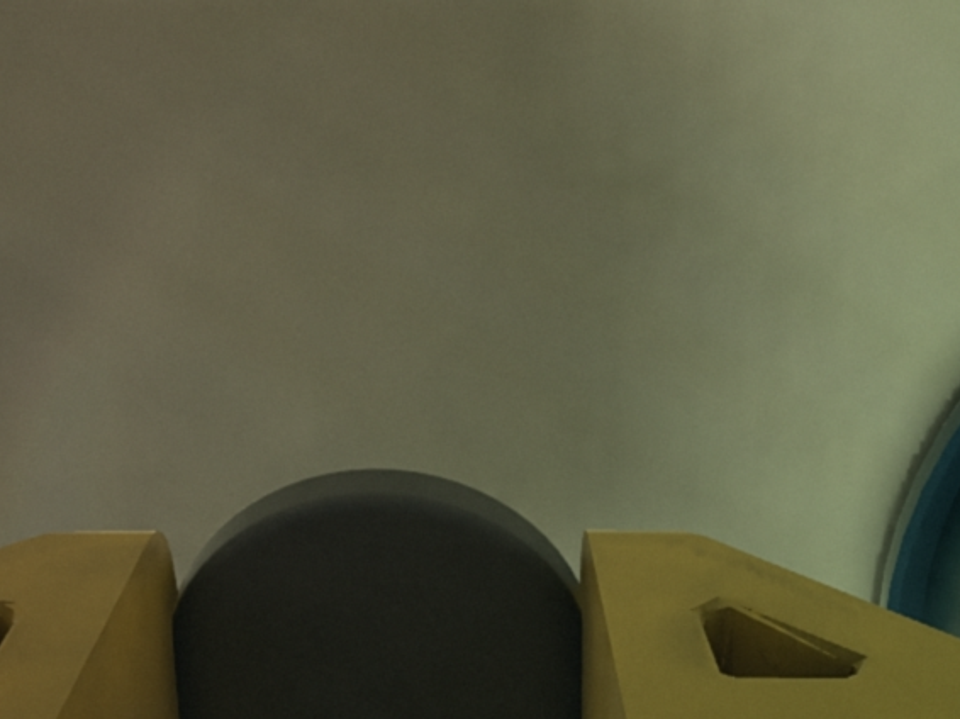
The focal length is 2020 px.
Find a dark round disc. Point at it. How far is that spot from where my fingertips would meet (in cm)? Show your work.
Where the fingertips would meet: at (379, 619), depth ≈ 9.0 cm
Dark round disc: at (418, 614), depth ≈ 8.7 cm
Ahead = object depth - fingertip depth = 8.7 - 9.0 = -0.3 cm
Right of the fingertips ≈ 0.2 cm
Down from the fingertips ≈ 0.0 cm
Total distance = √(ahead² + right² + down²) = √((-0.3)² + 0.2² + 0.0²) = 0.4 cm
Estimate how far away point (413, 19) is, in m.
0.18
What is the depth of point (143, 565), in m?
0.08
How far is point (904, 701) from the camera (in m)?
0.07
